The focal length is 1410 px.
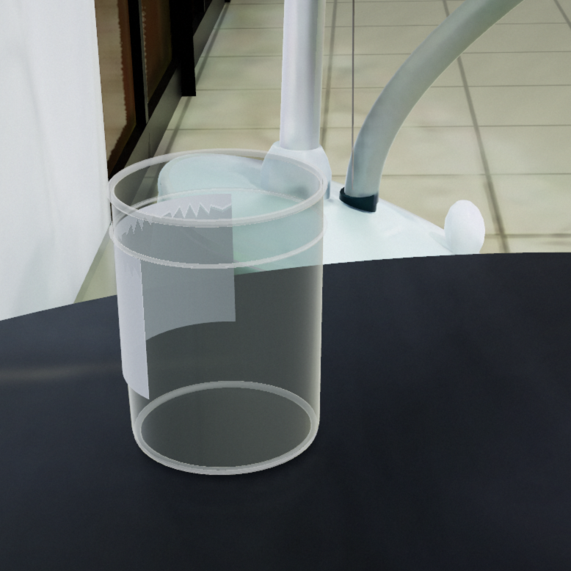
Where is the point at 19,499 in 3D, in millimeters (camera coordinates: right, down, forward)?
(-59, 48, 314)

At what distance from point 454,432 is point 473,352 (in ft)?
0.145

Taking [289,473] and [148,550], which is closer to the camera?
[148,550]

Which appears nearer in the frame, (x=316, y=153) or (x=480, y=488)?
(x=480, y=488)

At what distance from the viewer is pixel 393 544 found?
11.65 inches

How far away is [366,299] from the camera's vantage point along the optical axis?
412 mm

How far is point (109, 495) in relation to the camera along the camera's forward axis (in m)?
0.315

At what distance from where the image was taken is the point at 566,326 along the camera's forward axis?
0.392 m

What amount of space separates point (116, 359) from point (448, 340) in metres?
0.090

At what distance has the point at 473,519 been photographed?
30.5 centimetres

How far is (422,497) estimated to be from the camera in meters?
0.313

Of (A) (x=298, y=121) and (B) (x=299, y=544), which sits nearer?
(B) (x=299, y=544)

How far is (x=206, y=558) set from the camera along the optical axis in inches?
11.50

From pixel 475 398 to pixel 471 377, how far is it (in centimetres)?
1.1

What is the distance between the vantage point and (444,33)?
90.8 centimetres

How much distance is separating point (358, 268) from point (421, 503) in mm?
133

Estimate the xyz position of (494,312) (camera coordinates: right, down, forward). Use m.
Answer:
(0.059, 0.008, 0.402)
